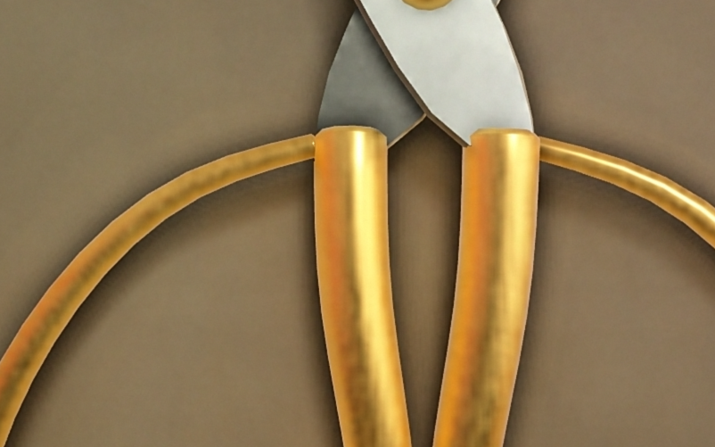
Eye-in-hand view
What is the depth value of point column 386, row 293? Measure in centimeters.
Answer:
10.0 centimeters.
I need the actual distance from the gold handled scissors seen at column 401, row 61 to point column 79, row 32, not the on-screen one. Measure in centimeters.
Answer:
4.6 centimeters.
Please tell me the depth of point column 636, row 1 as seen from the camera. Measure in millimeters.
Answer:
106 millimeters.
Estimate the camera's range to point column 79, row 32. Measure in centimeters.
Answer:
11.2 centimeters.
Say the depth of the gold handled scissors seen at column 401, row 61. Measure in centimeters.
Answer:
9.8 centimeters.
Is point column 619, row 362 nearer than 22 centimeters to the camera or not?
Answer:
Yep.
